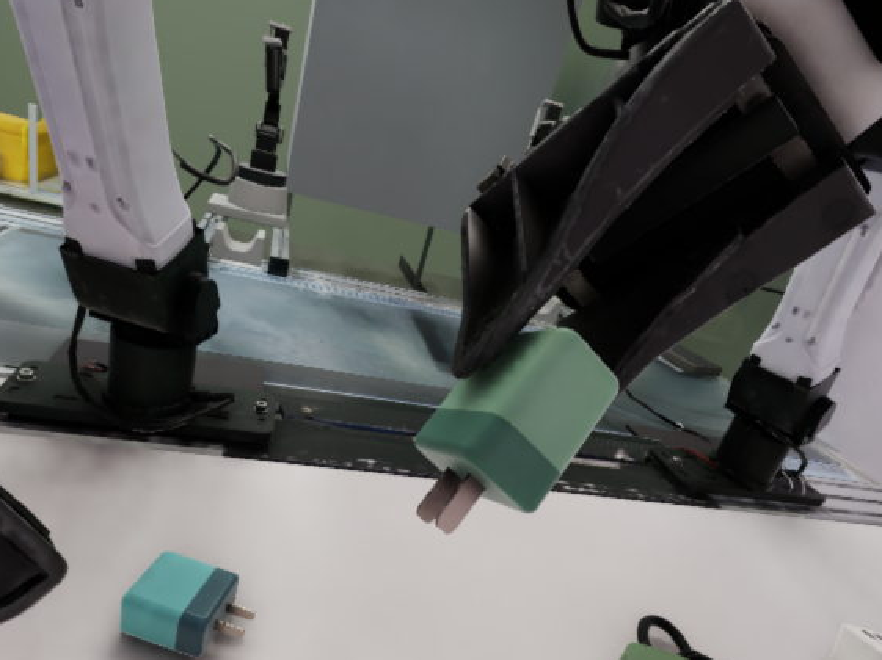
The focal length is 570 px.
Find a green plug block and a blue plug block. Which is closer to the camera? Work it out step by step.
Green plug block: pixel (509, 427), depth ~ 13.9 cm
Blue plug block: pixel (174, 585), depth ~ 29.5 cm
Comparison: 13.9 < 29.5
Closer to the camera: green plug block
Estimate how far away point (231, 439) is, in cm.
46.0
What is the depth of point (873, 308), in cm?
85.3
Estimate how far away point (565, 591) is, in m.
0.412
